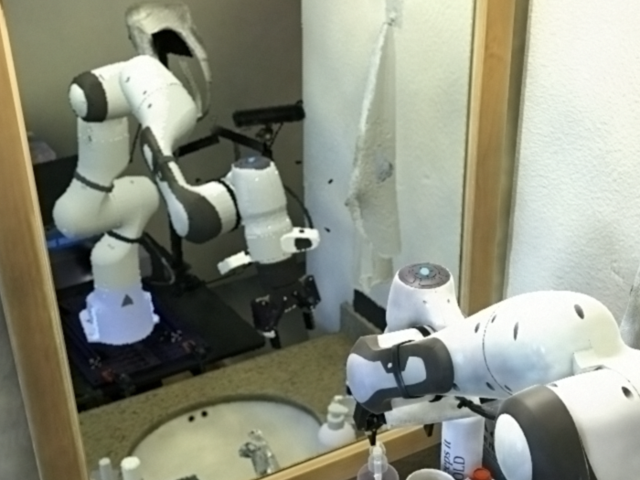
Q1. What is the depth value of the spot at (496, 49)?
A1. 1.43m.

Q2. Which one is closer up, the spot at (105, 22) or the spot at (607, 266)?
A2. The spot at (105, 22).

Q3. How much farther from the viewer is the spot at (302, 396) than the spot at (634, 283)?
A3. 0.25m.

Q4. Tell me the distance between the camera and the spot at (377, 428).
A4. 1.35m.

Q5. What depth does the camera see the spot at (305, 336) at?
A5. 1.46m.

Q6. Determine the distance from the spot at (377, 428) to the spot at (105, 22).
A6. 0.70m.

